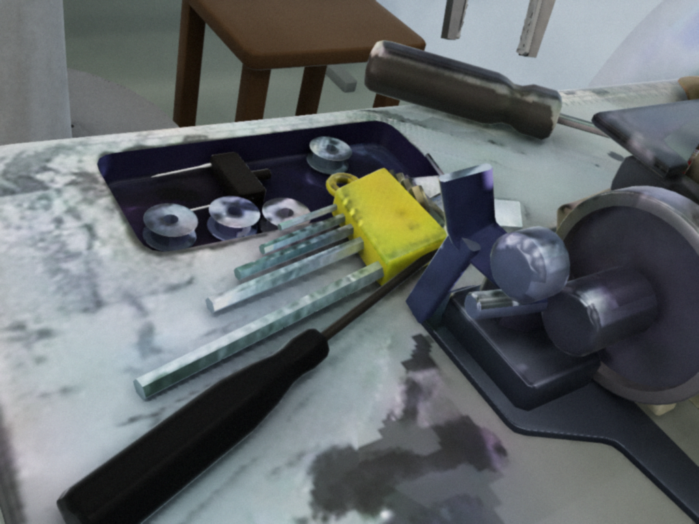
Work out whether the black screwdriver at 168,452 or the black pronged block at 246,187 is the more distant one.
Answer:
The black pronged block is further away.
How far is the silver bobbin at 223,216 from me, looking through this camera, in cm? No need to be exact.
Answer:
Somewhere near 31 cm.
Looking at this photo, what's the depth of pixel 649,447, in cm? No need to be exact.
Answer:
25 cm.
Depth to the dark bobbin winder at 528,346, please. I need it in cm. No need to be exact.
Answer:
The dark bobbin winder at 528,346 sits about 26 cm away.
Need depth of the long screwdriver at 467,102 from the camera. I need it in cm. No need to be exact.
Answer:
That's 40 cm.
